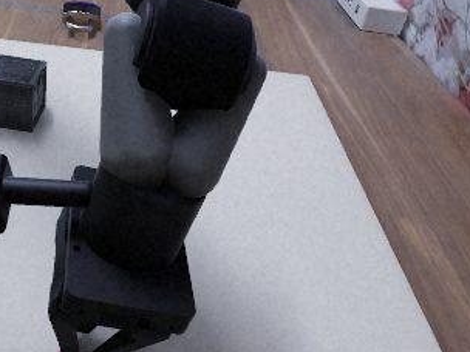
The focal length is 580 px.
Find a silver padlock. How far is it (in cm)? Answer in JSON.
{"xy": [73, 20], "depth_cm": 83.2}
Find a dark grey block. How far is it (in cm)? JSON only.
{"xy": [19, 107], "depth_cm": 55.8}
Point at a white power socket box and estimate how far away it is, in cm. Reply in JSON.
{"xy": [361, 8], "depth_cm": 98.3}
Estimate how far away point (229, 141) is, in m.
0.285
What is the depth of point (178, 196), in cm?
28.0
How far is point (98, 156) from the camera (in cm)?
55.0
